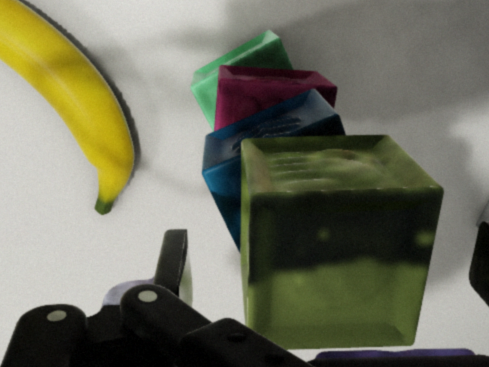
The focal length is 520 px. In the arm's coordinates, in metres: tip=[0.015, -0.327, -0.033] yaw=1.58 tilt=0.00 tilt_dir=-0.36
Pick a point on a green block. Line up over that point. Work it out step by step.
Green block: pixel (201, 84)
Where the gripper would land: (308, 198)
Offset right in the picture ≈ -0.043 m
Offset up in the picture ≈ 0.024 m
Picture right, in the arm's axes = (cos(yaw), sin(yaw)) = (cos(1.58), sin(1.58)) = (-0.009, 1.000)
Picture up, in the arm's axes = (-sin(yaw), cos(yaw)) = (-1.000, -0.009)
Move = offset right × picture right + offset up × picture up = -0.043 × (-0.009, 1.000) + 0.024 × (-1.000, -0.009) = (-0.024, -0.043) m
Goal = tip + move = (0.015, -0.327) + (-0.024, -0.043) = (-0.009, -0.370) m
Distance to move = √((-0.024)² + (-0.043)²) = 0.049 m
Lined up to begin with (within 0.02 m)? 0.049 ≥ 0.02, so no
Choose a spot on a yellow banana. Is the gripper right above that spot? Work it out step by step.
Yellow banana: pixel (114, 161)
Where the gripper would land: (308, 198)
Offset right in the picture ≈ -0.100 m
Offset up in the picture ≈ -0.025 m (as if seen from straight overhead; perspective puts the point's pixel above the landing spot)
Picture right, in the arm's axes = (cos(yaw), sin(yaw)) = (cos(1.58), sin(1.58)) = (-0.009, 1.000)
Picture up, in the arm's axes = (-sin(yaw), cos(yaw)) = (-1.000, -0.009)
Move = offset right × picture right + offset up × picture up = -0.100 × (-0.009, 1.000) + (-0.025) × (-1.000, -0.009) = (0.026, -0.100) m
Goal = tip + move = (0.015, -0.327) + (0.026, -0.100) = (0.041, -0.427) m
Distance to move = √(0.026² + (-0.100)²) = 0.103 m
Lined up (within 0.02 m)? 0.103 ≥ 0.02, so no
